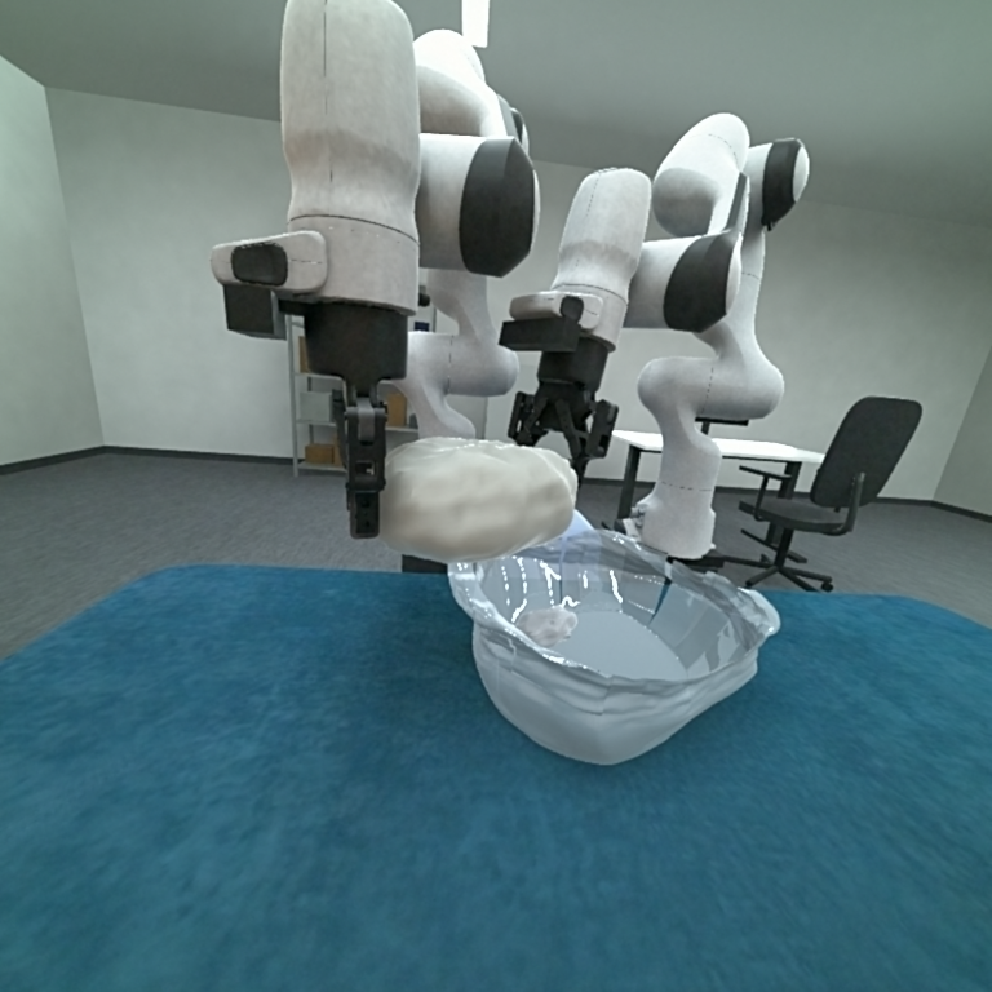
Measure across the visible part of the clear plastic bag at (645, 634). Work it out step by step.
Actual size ≈ 31.3 cm
Edges: (480, 677), (769, 603)
Size in pixels = √((769 - 480)² + (677 - 603)²) = 298 px
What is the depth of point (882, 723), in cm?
45.4
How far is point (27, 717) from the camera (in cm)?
36.9
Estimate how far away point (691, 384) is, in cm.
76.8
